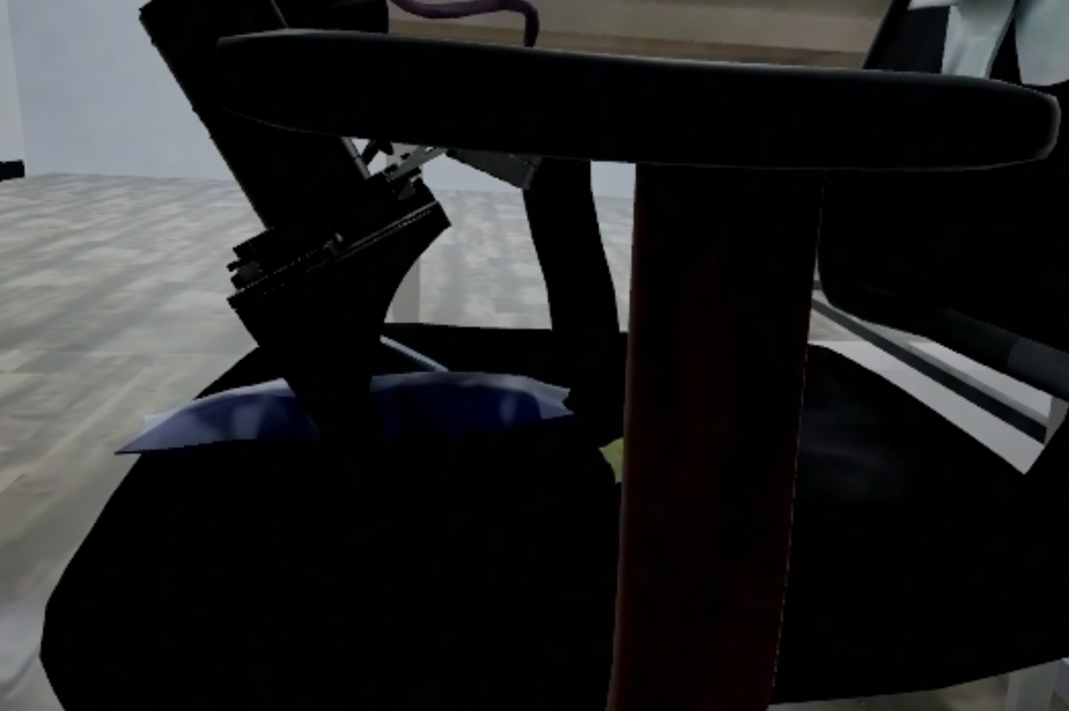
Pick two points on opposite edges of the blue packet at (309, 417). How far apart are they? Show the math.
Real size ≈ 20.4 cm
Endpoints: (145, 424), (565, 407)
Size in pixels = √((565 - 145)² + (424 - 407)²) = 420 px
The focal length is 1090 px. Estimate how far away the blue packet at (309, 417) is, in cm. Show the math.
Distance from the camera = focal length · real size / size in pixels = 1090 · 20.4 / 420 = 52.9 cm
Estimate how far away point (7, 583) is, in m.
1.405
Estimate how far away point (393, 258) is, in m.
0.480
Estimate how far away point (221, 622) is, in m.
0.392
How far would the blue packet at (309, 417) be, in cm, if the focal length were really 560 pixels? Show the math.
Distance from the camera = focal length · real size / size in pixels = 560 · 20.4 / 420 = 27.2 cm
